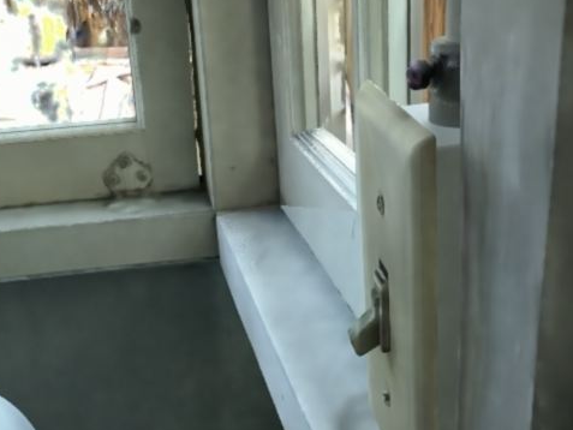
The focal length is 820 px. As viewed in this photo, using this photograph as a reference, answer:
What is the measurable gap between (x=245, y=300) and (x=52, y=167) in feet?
0.83

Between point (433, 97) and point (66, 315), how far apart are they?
52.9 centimetres

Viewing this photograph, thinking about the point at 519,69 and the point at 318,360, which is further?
the point at 318,360

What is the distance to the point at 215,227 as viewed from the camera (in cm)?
68.3

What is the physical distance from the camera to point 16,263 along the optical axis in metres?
0.66

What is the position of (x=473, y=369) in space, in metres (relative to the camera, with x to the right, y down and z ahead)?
(0.045, 0.037, 0.198)

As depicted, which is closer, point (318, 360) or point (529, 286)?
point (529, 286)

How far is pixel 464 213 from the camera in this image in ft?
0.64

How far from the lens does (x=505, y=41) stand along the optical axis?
6.48 inches

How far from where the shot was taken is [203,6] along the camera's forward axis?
625mm

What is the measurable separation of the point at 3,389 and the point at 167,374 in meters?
0.14

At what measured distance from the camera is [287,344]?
0.45 m

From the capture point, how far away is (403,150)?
0.627ft

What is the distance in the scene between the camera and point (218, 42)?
25.02 inches

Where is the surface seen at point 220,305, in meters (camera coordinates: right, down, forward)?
(-0.057, 0.078, 0.703)

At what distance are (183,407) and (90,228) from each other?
188 millimetres

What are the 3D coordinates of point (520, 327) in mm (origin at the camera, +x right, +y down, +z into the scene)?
(48, 23, 170)

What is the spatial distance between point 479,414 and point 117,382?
0.56m

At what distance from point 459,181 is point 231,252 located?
1.329 ft

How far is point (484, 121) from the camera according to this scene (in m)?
0.18
